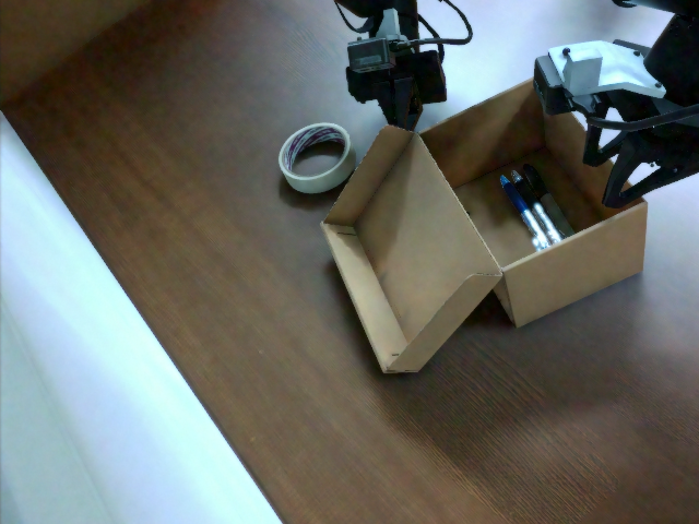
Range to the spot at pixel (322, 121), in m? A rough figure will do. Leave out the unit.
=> 0.91
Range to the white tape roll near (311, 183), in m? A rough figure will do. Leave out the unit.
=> 0.83
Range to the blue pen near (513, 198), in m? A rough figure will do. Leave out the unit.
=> 0.74
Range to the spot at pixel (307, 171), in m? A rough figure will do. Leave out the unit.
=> 0.87
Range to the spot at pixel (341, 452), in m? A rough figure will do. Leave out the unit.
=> 0.65
